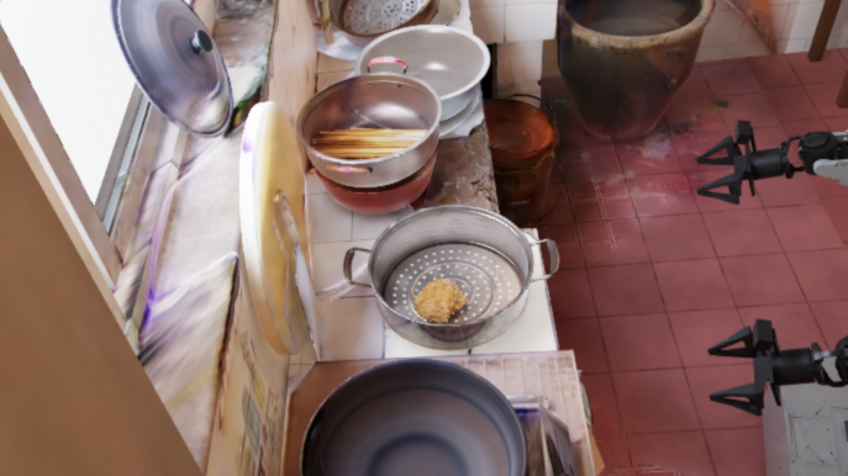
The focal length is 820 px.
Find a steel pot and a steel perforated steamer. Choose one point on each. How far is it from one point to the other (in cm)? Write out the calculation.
Steel pot: at (378, 93), depth ≈ 176.0 cm
Steel perforated steamer: at (489, 236), depth ≈ 159.6 cm
Offset in the image plane ≈ 38.4 cm
Depth offset = 176.0 − 159.6 = 16.4 cm
Distance = √(offset in the image plane² + depth offset²) = √(38.4² + 16.4²) = 41.8 cm
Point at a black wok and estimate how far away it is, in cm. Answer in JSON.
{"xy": [454, 470], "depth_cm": 113.9}
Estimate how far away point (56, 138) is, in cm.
95.1
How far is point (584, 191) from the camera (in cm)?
278.7
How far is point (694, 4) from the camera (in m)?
2.71
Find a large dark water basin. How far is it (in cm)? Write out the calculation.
Pixel: (627, 22)
Edges: (558, 49), (698, 49)
Apparent span = 698 − 558 = 140 px
Physical span ≈ 44.3 cm
Depth = focal length × physical span / apparent span = 820 × 44.3 / 140 = 259.5 cm
